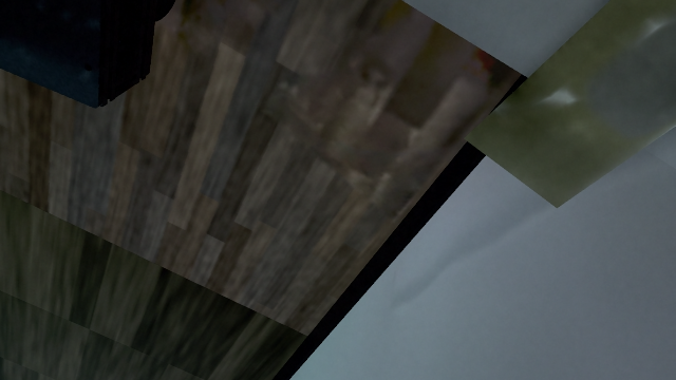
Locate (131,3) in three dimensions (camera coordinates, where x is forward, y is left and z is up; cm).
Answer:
(58.6, 29.2, 26.3)

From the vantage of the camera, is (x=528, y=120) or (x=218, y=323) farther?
(x=218, y=323)

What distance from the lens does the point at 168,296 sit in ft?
4.973

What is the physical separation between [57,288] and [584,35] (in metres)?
1.942

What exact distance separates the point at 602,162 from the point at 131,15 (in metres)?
0.652

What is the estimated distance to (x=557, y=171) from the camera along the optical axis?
125 millimetres

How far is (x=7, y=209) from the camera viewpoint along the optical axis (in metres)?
1.383

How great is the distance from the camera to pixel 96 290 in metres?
1.575

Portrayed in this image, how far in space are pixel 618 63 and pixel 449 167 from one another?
903mm

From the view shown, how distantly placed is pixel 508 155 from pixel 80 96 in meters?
0.611

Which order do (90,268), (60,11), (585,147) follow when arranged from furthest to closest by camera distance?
(90,268) > (60,11) > (585,147)

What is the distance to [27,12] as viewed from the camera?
1.672 ft

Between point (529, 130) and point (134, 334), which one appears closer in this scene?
point (529, 130)

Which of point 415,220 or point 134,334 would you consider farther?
point 134,334

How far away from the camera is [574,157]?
0.121m

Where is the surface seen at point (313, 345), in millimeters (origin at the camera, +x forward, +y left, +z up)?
(1381, 83, -518)

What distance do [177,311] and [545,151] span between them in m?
1.656

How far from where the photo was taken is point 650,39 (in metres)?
0.099

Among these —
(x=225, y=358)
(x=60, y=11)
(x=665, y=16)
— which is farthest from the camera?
(x=225, y=358)

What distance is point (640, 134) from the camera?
0.113 m

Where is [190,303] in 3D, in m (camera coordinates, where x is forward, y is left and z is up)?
(1.519, 0.539, -0.415)

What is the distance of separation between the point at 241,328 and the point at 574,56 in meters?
1.610

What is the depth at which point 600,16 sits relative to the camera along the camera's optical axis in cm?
10.5
